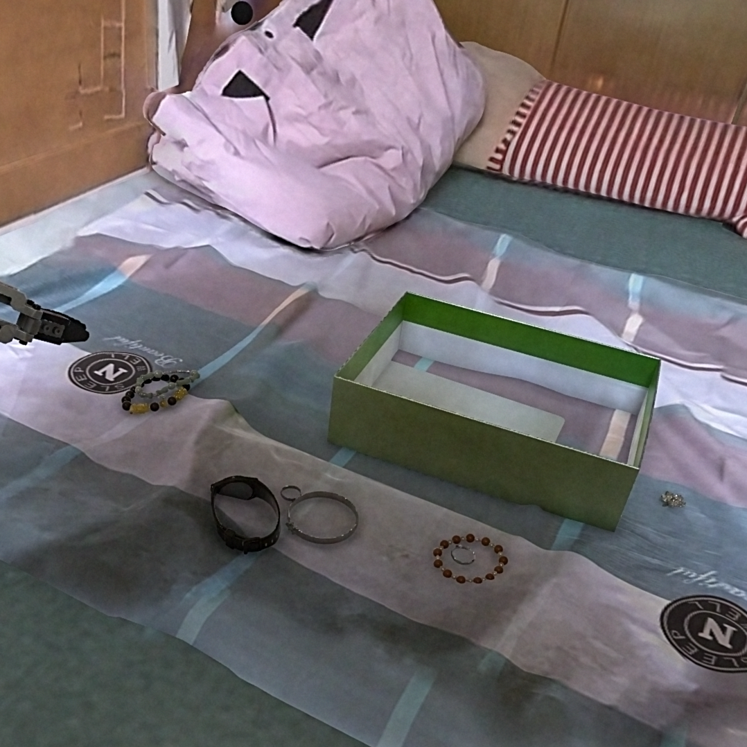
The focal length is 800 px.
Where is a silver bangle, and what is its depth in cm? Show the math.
Location: (330, 541)
Edges: (287, 511), (358, 523)
Apparent span = sqrt((358 - 287)**2 + (523 - 511)**2) = 72 px
Actual span ~ 6.0 cm
Distance from the camera = focal length * actual span / apparent span = 800 * 6.0 / 72 = 66.7 cm
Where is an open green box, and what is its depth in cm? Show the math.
Location: (402, 409)
Edges: (341, 366), (645, 447)
Apparent span = sqrt((645 - 341)**2 + (447 - 366)**2) = 315 px
Actual span ~ 29.2 cm
Distance from the camera = focal length * actual span / apparent span = 800 * 29.2 / 315 = 74.2 cm
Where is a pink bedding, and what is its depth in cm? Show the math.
Location: (312, 156)
Edges: (250, 25), (394, 223)
Apparent span = sqrt((394 - 250)**2 + (223 - 25)**2) = 245 px
Actual span ~ 35.9 cm
Distance from the camera = focal length * actual span / apparent span = 800 * 35.9 / 245 = 117.2 cm
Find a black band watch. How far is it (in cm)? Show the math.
Location: (251, 488)
Edges: (214, 520), (279, 506)
Apparent span = sqrt((279 - 214)**2 + (520 - 506)**2) = 66 px
Actual span ~ 5.3 cm
Distance from the camera = focal length * actual span / apparent span = 800 * 5.3 / 66 = 64.2 cm
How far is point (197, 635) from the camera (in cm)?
56.8
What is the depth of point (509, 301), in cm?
104.7
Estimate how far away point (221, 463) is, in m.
0.700
